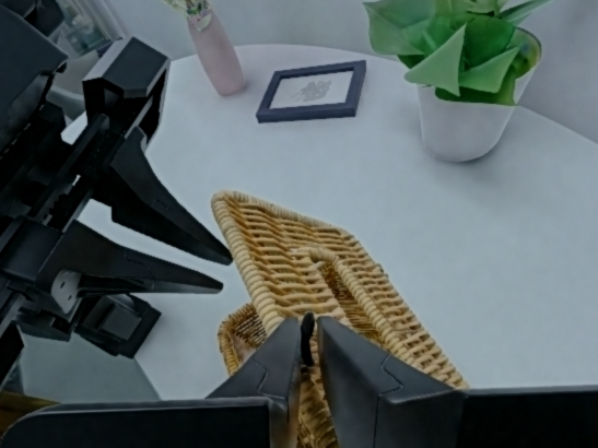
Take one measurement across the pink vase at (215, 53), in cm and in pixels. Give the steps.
Actual span ~ 5.8 cm
Endpoints: (200, 60), (232, 46)
Apparent span = sqrt((232 - 200)**2 + (60 - 46)**2) = 35 px
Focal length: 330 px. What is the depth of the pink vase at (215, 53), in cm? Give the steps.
Distance from the camera = focal length * actual span / apparent span = 330 * 5.8 / 35 = 54.7 cm
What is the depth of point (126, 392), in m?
1.21
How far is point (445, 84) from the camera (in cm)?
25.1
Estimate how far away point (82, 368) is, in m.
1.32
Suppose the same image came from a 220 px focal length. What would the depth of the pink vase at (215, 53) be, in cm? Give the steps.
Distance from the camera = focal length * actual span / apparent span = 220 * 5.8 / 35 = 36.5 cm
